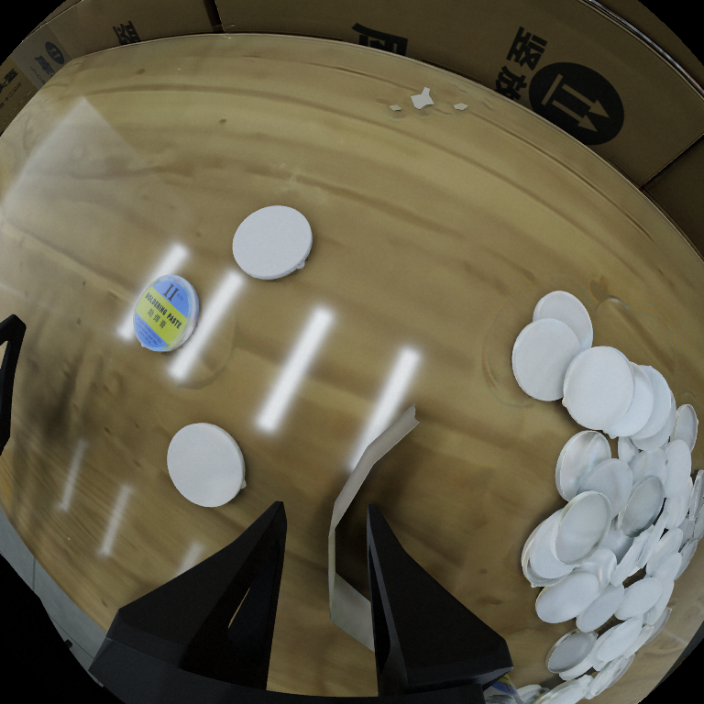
> Tell me how far it is between the spot at pixel 494,445 and the labelled lid at 161,313. I need it in metres.
0.236 m
> How far is the spot at pixel 289,506 located from the white plastic lid at 549,602 in metres?
0.214 m
> How far is the labelled lid at 161,313 from where the picture was taken in metres?
0.185 m
> Along the viewing direction, how far away is the white plastic lid at 549,602 in metres?
0.149 m
> distance camera the spot at pixel 153,392
I need it in metres.
0.184 m
> Farther one, the spot at pixel 560,268 or the spot at pixel 11,340?
the spot at pixel 560,268
> Camera-wise, the spot at pixel 494,445 or the spot at pixel 397,158, which is closer?
the spot at pixel 494,445
